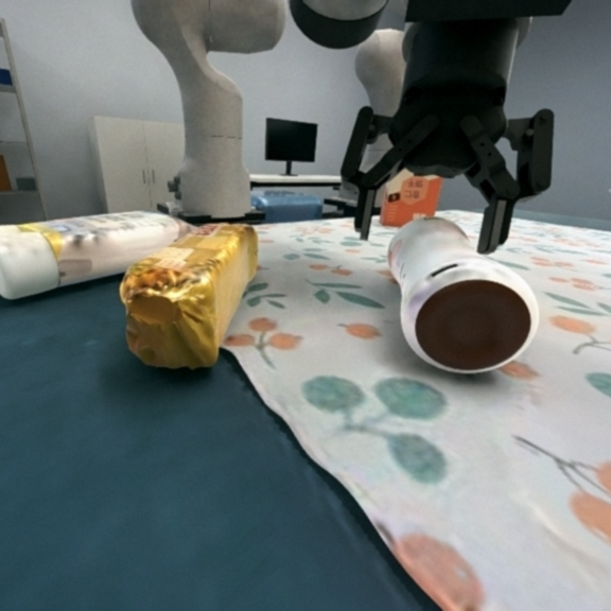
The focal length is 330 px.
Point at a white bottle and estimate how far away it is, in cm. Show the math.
Pixel: (438, 264)
Endpoints: (412, 348), (487, 258)
Span in pixels = √((487 − 412)² + (348 − 258)²) = 117 px
Physical span ≈ 6.0 cm
Distance = focal length × physical span ÷ span in pixels = 330 × 6.0 ÷ 117 = 16.9 cm
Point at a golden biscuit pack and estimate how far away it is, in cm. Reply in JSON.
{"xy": [191, 296], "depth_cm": 15.2}
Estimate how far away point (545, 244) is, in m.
0.546
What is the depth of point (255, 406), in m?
0.162
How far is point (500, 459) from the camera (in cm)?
13.3
